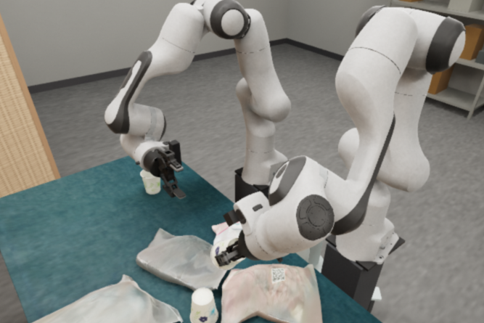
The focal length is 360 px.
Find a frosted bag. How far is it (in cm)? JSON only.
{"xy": [257, 286], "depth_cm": 97.4}
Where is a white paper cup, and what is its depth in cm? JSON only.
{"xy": [204, 300], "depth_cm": 89.2}
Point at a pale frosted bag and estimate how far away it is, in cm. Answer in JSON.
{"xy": [133, 317], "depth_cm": 88.5}
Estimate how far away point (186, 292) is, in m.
1.002
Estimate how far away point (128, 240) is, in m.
1.156
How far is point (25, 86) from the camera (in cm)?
181.0
